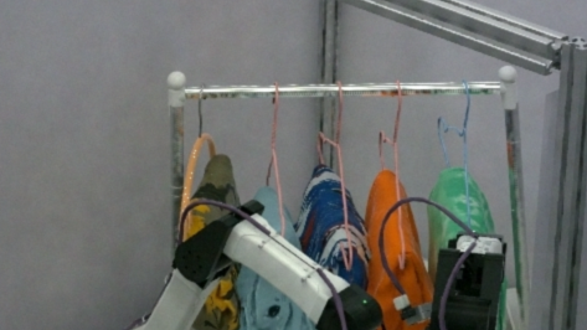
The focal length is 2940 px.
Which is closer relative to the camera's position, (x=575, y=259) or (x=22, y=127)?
(x=575, y=259)

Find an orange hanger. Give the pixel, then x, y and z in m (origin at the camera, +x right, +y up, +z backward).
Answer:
(209, 138), at (-0.134, 0.042, -4.649)

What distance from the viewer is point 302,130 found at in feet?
16.65

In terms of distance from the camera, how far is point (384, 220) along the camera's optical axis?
4376 mm

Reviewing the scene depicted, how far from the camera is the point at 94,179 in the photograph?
470.0cm

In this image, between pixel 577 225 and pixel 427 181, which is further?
pixel 427 181

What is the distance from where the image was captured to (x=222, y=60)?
4.85m

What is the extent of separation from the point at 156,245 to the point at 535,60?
1.65 metres

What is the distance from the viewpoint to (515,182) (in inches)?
181.60

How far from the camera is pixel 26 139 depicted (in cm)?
454.8

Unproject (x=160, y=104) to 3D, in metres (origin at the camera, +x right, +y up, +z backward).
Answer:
(-0.215, 0.098, -4.766)

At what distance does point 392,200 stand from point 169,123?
416 mm

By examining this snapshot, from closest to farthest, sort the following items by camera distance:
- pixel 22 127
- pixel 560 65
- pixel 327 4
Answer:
pixel 560 65 → pixel 22 127 → pixel 327 4

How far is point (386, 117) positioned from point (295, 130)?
16.3 centimetres

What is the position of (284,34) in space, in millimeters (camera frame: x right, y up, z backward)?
(-15, 221, -4956)

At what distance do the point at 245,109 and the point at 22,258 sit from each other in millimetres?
522

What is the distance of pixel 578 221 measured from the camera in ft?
11.13

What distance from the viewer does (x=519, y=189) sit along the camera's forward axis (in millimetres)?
4618

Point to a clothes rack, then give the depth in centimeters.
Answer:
(515, 300), 485.7 centimeters
